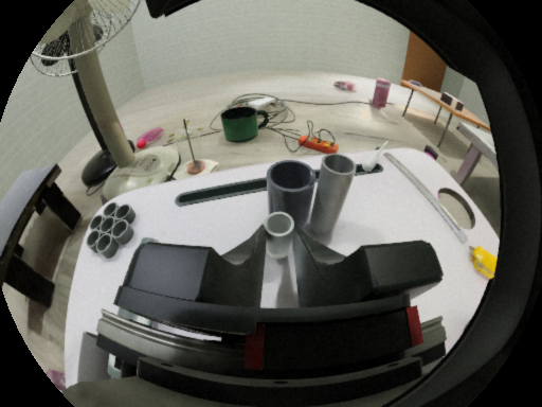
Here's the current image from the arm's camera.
Kindly provide the distance between the black table at (65, 214) and the long thin grey strip at (458, 231). Report lengths in inches. No need to be exact. -> 42
Estimate the camera's range to the pipe at (277, 231). Report lengths in inches. No need to be exact. -> 6
So how far away from us is the orange power strip at (322, 145) in this picture (inches)? No need to be exact. -> 28
Quick one: depth of the long thin grey strip at (458, 231) (inches)? No need to be exact. -> 7
what is distance of the floor fan at (140, 172) to the camera
Report lengths in inches. No need to be exact. -> 23
What's the range from the camera to the black table at (65, 214) (inches)? No need to be exact. -> 17
